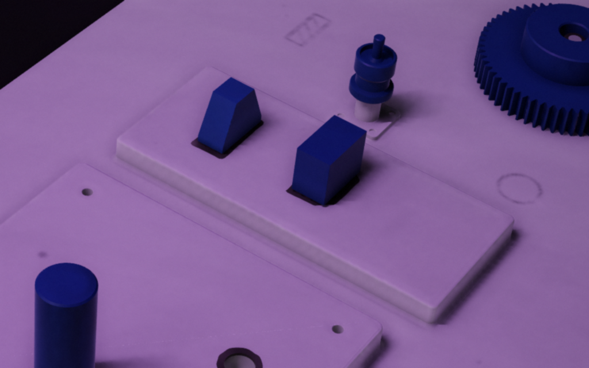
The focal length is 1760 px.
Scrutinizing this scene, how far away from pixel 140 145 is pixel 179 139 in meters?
0.01

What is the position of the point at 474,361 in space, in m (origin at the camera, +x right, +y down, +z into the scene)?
(0.052, 0.051, 0.509)

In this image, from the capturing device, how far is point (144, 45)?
1.984ft

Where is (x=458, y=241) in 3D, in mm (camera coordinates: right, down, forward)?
(50, 18, 535)

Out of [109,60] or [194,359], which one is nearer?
[194,359]

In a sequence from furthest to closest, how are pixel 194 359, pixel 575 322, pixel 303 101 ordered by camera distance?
1. pixel 303 101
2. pixel 575 322
3. pixel 194 359

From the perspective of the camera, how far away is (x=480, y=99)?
0.60m

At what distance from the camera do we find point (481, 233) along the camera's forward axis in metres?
0.54

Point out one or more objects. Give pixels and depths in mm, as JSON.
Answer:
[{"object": "small blue block", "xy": [230, 100], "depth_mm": 547}, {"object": "large blue gear", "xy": [535, 75], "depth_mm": 599}, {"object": "blue stepped cylinder", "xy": [375, 80], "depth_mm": 569}]

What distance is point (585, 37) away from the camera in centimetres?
60.5

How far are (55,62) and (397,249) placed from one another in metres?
0.14

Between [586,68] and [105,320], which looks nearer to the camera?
[105,320]

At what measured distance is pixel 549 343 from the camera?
518 mm

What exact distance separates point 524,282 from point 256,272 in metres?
0.08

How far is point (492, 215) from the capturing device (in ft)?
1.79

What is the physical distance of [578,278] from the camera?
540 mm

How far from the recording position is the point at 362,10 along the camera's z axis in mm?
634

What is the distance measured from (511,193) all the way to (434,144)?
0.03 metres
